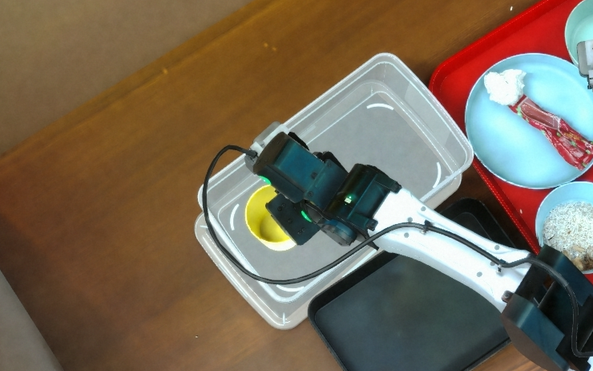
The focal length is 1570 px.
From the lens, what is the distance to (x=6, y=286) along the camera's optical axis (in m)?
1.965

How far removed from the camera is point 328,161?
173.1cm

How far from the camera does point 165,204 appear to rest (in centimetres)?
204.3

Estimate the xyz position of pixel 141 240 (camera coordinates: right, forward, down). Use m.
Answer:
(-0.201, 2.031, 0.071)

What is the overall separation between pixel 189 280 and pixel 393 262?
26.2 centimetres

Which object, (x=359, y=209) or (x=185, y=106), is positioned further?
(x=185, y=106)

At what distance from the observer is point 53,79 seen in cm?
195.4

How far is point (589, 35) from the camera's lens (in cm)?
208.5

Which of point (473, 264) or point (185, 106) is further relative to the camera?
point (185, 106)

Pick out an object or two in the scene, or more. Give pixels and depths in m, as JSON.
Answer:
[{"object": "crumpled white tissue", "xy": [502, 83], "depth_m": 2.032}, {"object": "red wrapper", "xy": [566, 135], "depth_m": 2.033}, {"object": "light blue bowl", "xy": [570, 189], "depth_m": 1.997}]

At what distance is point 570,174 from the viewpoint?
6.667ft

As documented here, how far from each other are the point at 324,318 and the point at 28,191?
42.1 centimetres

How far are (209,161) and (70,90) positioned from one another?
7.95 inches

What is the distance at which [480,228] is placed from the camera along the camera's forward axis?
2.022 meters

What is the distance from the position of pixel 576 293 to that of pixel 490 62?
0.550 metres

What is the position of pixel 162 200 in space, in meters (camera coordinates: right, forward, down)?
(-0.175, 2.045, 0.019)

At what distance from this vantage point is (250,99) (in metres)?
2.079

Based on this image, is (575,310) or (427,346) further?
(427,346)
